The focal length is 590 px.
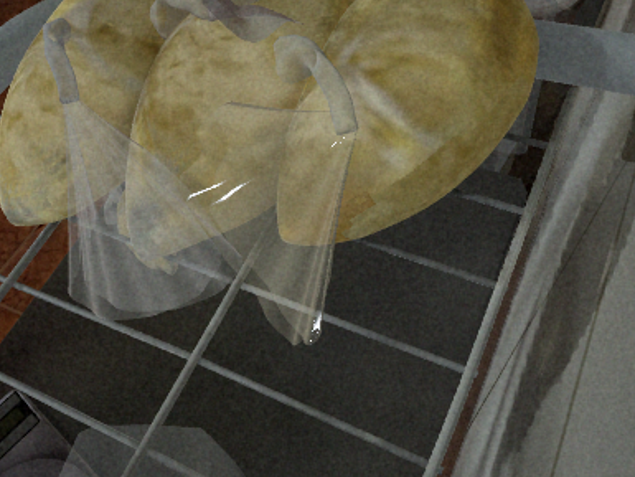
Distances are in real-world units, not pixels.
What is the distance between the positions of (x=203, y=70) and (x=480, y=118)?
0.094 metres

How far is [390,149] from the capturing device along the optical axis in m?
0.190

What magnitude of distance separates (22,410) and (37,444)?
0.049 meters

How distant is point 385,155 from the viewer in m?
0.191

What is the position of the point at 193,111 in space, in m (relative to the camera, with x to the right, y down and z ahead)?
(-0.043, -0.043, 0.203)

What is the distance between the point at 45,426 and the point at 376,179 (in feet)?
1.838

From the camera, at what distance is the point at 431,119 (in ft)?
0.626

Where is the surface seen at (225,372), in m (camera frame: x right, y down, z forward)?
(-0.032, 0.047, 0.202)

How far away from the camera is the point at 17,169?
22.1 centimetres

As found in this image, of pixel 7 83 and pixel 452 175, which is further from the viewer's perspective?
pixel 7 83

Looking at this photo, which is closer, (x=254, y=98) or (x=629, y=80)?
(x=254, y=98)

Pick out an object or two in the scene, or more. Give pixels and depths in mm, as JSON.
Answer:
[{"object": "filled yellow bag", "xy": [129, 271], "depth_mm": 170}]

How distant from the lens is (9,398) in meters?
0.631

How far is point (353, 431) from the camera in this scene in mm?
189

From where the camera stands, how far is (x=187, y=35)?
8.43 inches

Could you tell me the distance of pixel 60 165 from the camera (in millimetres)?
220

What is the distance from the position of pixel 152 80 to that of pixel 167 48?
1.3 cm

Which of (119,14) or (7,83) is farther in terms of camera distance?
(7,83)
